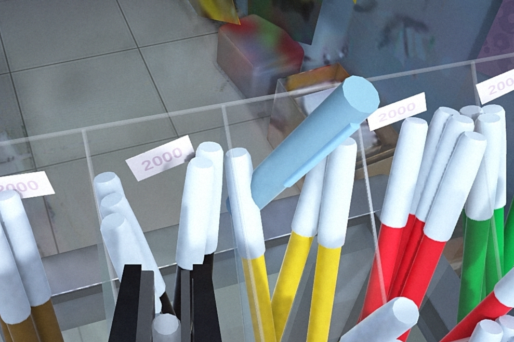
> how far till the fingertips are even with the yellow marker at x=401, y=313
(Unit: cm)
0.7 centimeters.
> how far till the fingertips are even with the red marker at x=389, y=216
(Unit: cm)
8.0 centimeters.
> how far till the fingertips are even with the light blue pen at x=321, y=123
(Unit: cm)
4.4 centimeters.
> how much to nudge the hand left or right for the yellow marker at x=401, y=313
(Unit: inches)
2.4 inches right or so.
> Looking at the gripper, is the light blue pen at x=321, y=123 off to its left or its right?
I'm going with right.
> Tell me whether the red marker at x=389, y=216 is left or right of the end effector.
My answer: right.
